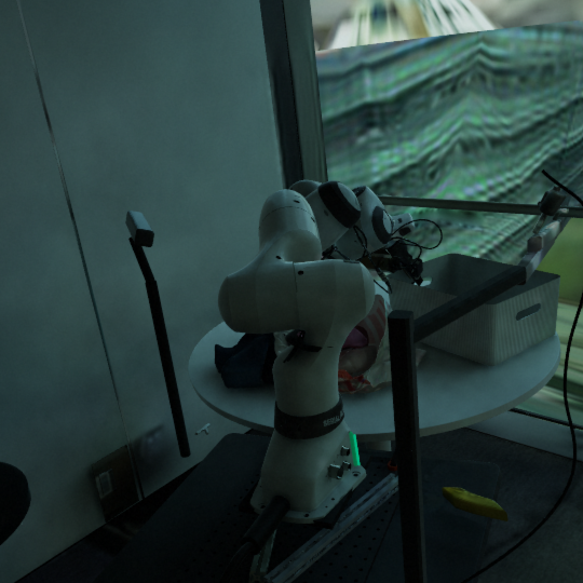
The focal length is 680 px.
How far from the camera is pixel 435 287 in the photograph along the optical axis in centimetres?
203.3

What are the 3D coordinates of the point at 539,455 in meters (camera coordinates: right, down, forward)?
(0.937, 0.619, 2.543)

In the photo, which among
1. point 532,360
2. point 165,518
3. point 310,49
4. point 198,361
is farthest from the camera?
point 310,49

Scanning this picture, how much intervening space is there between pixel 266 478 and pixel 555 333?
1.049m

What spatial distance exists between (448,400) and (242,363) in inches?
20.15

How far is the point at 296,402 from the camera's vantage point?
1.118 meters

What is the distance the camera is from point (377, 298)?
176.0cm

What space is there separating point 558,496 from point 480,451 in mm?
364

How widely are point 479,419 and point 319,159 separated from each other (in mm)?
1848

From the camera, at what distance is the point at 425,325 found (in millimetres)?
781

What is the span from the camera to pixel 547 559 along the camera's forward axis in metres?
2.029

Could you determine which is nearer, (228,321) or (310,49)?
(228,321)

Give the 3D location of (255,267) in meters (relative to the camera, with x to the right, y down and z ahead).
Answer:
(-0.058, -0.038, 1.096)

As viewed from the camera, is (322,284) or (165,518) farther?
(165,518)

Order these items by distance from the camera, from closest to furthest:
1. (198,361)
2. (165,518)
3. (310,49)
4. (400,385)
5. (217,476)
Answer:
(400,385) → (165,518) → (217,476) → (198,361) → (310,49)

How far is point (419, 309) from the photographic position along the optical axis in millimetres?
1824

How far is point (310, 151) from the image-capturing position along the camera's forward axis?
3.036m

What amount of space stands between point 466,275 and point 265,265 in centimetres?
108.3

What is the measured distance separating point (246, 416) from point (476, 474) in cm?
55.5

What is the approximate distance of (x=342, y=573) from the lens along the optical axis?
106.3cm

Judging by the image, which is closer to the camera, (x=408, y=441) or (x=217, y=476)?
(x=408, y=441)

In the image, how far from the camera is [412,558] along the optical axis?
855 millimetres

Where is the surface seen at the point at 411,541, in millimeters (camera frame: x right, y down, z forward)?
(153, 317, 846)
